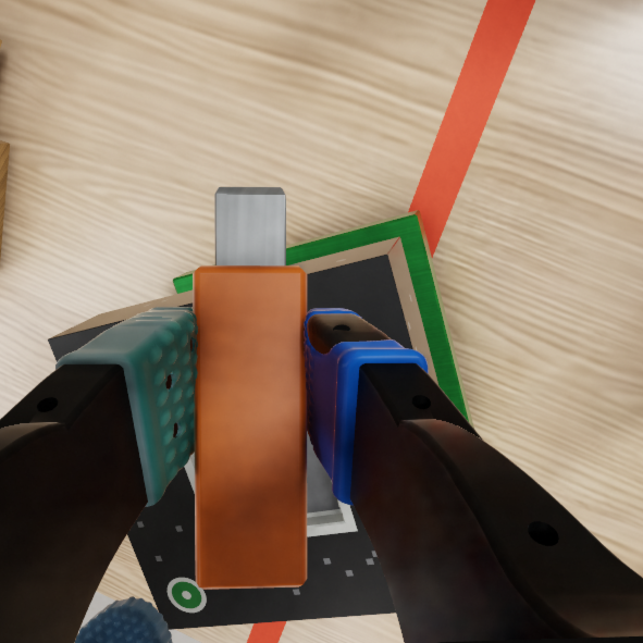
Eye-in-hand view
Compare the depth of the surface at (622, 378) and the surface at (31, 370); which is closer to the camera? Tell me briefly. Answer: The surface at (622, 378) is closer to the camera.
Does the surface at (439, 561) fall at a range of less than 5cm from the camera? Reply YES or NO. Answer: NO
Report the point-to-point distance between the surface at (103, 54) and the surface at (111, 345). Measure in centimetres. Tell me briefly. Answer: Just about 27.5cm.
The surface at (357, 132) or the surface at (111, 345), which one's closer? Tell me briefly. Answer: Should be the surface at (111, 345).
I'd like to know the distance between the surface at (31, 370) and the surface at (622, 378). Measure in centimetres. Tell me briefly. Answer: They're about 33.9cm apart.
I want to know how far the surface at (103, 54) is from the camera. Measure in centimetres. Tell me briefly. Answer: The camera is 31.5cm from the surface at (103, 54).
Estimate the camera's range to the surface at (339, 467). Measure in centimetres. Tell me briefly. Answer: It's about 10.2cm away.
